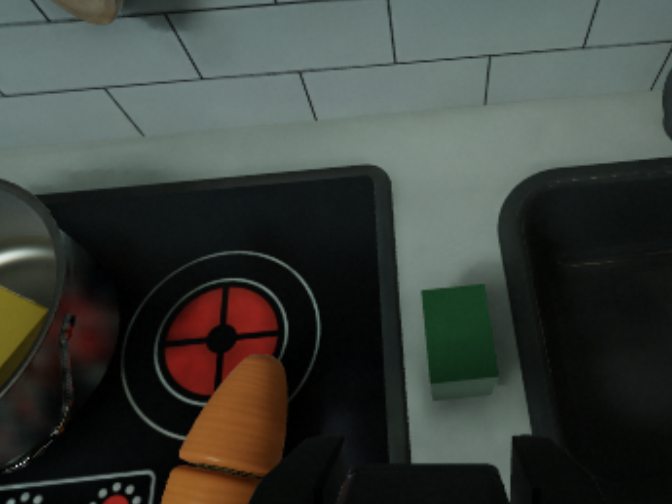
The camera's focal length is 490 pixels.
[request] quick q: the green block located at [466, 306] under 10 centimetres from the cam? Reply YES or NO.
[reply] NO
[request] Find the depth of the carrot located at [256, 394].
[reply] 19.3 centimetres
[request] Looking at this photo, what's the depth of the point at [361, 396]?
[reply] 21.3 centimetres
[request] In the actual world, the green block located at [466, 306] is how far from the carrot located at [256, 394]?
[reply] 8.7 centimetres
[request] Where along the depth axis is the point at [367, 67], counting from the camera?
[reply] 25.9 centimetres
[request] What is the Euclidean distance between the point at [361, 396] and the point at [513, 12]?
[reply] 19.1 centimetres
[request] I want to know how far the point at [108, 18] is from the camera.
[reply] 21.8 centimetres
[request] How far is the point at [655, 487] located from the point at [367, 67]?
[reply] 25.0 centimetres
